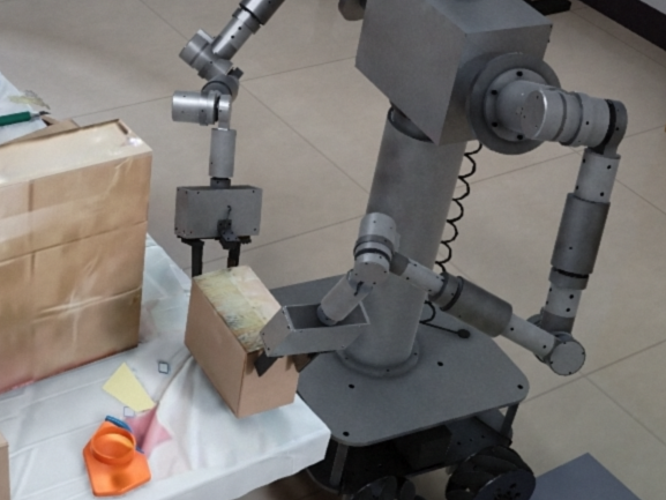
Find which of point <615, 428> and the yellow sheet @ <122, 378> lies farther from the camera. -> point <615, 428>
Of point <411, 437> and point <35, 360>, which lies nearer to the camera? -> point <35, 360>
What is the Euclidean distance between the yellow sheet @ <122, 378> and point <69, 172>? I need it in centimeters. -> 43
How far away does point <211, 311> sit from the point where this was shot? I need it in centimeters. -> 205
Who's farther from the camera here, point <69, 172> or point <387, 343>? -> point <387, 343>
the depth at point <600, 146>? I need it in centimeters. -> 188
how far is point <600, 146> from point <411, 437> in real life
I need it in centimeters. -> 87
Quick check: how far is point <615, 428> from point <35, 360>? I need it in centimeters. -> 153
